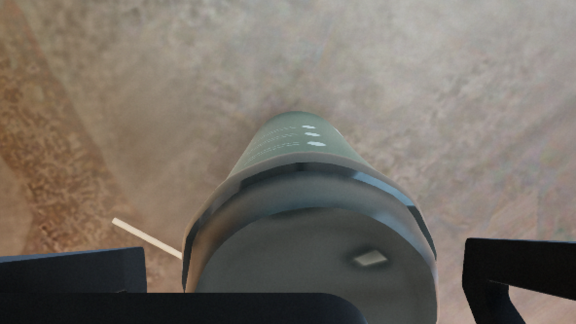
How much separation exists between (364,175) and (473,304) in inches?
1.80

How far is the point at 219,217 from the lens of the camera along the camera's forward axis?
137 mm

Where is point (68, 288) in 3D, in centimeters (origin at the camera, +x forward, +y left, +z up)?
(8.8, 4.1, -2.3)

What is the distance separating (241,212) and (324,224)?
23 mm

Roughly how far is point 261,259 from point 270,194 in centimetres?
1.8

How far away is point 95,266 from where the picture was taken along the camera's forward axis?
0.323 ft

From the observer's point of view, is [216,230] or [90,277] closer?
[90,277]

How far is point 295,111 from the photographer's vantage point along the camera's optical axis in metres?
0.264

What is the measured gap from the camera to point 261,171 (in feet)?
0.465

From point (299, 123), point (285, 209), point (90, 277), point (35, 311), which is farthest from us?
point (299, 123)

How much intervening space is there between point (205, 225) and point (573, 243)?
0.315 feet

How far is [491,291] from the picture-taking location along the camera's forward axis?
11.5 cm

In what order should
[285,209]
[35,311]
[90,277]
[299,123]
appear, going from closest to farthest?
[35,311] < [90,277] < [285,209] < [299,123]

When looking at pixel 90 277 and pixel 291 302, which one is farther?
pixel 90 277

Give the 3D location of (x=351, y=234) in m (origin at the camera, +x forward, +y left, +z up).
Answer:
(0.130, -0.017, -0.020)

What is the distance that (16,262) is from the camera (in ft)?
0.238

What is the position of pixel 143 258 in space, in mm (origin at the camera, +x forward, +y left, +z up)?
(128, 39, -26)

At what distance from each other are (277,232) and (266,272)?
1.4cm

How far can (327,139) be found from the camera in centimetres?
18.9

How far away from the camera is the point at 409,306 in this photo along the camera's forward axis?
0.448ft

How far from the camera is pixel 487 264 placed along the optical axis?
113mm

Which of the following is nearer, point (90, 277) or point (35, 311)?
point (35, 311)
